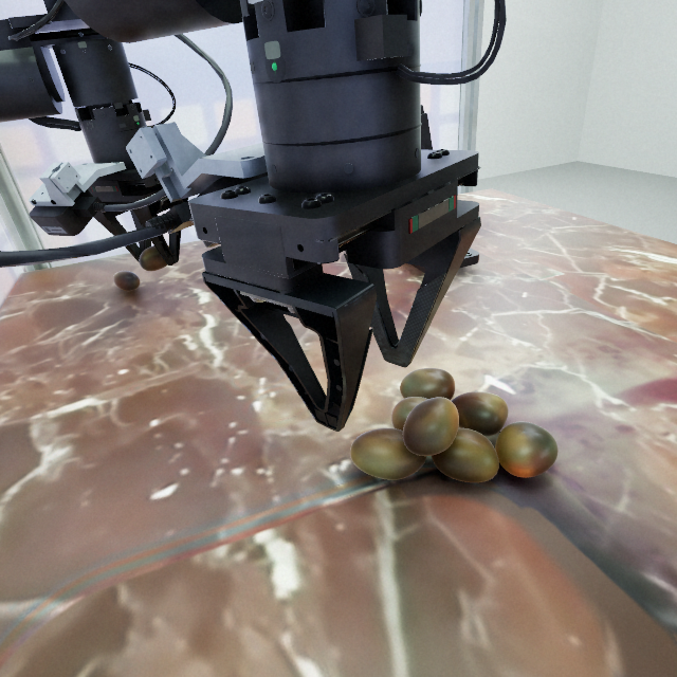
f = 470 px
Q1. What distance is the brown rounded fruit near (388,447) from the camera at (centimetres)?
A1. 27.5 cm

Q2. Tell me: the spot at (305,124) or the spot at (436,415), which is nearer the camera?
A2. the spot at (305,124)

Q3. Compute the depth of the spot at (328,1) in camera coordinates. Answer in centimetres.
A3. 12.8 cm

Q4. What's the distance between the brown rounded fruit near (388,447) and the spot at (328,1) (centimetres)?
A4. 21.6 cm

